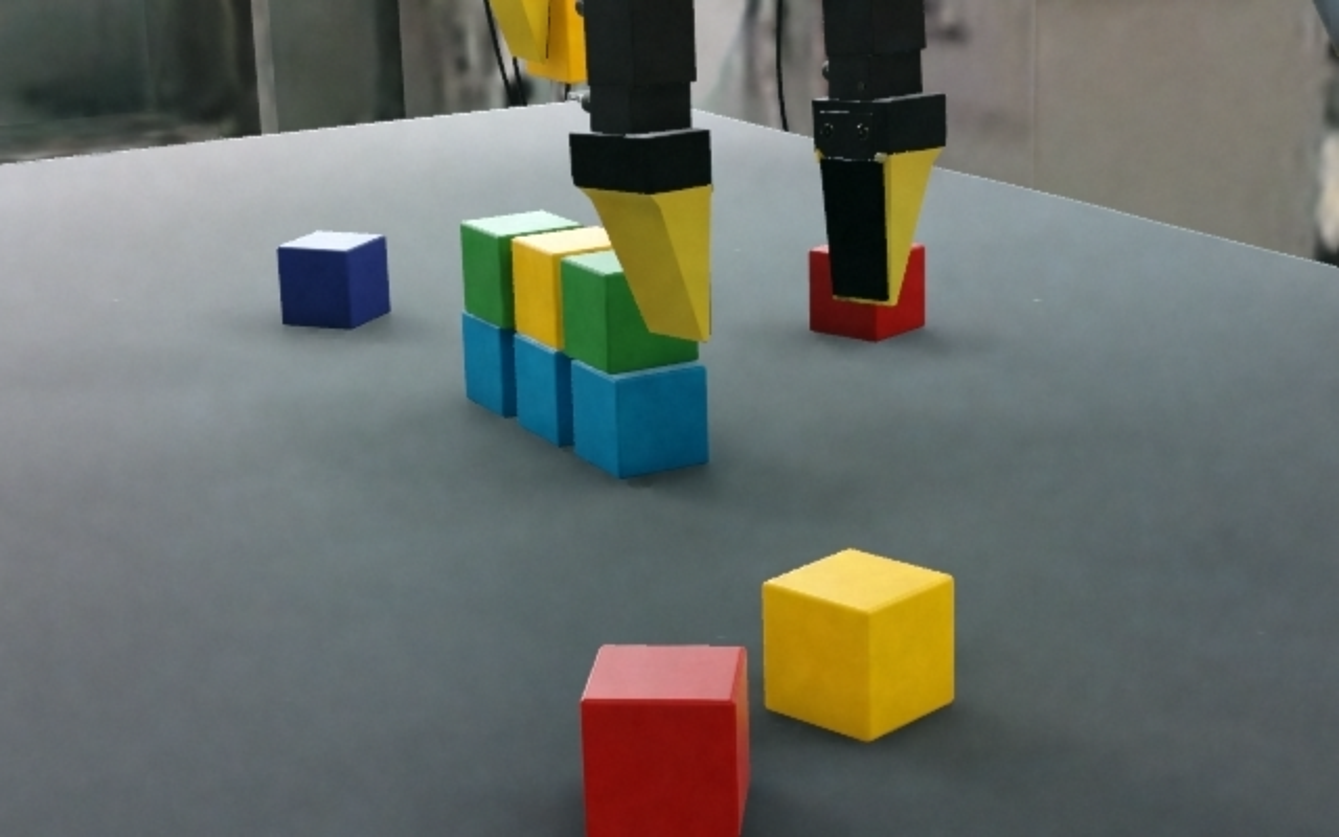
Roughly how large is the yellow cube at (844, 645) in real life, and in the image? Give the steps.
Actual span ≈ 4.1 cm
Edge pixels: (764, 645), (953, 645)
Span in the image = 953 − 764 = 189 px
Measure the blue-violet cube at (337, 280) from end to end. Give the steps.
Actual span ≈ 4.0 cm
Edge pixels: (280, 284), (388, 277)
Span in the image = √((388 − 280)² + (284 − 277)²) = 108 px
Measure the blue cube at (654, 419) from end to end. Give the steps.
Actual span ≈ 4.1 cm
Edge pixels: (573, 419), (706, 419)
Span in the image = 706 − 573 = 133 px
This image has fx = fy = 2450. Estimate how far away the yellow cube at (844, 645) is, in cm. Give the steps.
Distance from the camera = focal length × actual span ÷ span in the image = 2450 × 4.1 ÷ 189 = 53.1 cm
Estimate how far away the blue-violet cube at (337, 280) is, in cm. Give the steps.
Distance from the camera = focal length × actual span ÷ span in the image = 2450 × 4.0 ÷ 108 = 90.7 cm
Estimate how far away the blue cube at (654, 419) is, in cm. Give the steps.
Distance from the camera = focal length × actual span ÷ span in the image = 2450 × 4.1 ÷ 133 = 75.5 cm
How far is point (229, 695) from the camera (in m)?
0.557
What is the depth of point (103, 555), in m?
0.657
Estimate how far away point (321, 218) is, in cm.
110.5
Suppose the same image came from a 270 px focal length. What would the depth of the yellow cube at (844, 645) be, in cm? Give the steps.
Distance from the camera = focal length × actual span ÷ span in the image = 270 × 4.1 ÷ 189 = 5.9 cm
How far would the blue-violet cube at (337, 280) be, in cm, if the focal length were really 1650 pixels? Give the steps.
Distance from the camera = focal length × actual span ÷ span in the image = 1650 × 4.0 ÷ 108 = 61.1 cm
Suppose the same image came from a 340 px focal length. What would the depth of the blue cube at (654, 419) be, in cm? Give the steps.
Distance from the camera = focal length × actual span ÷ span in the image = 340 × 4.1 ÷ 133 = 10.5 cm
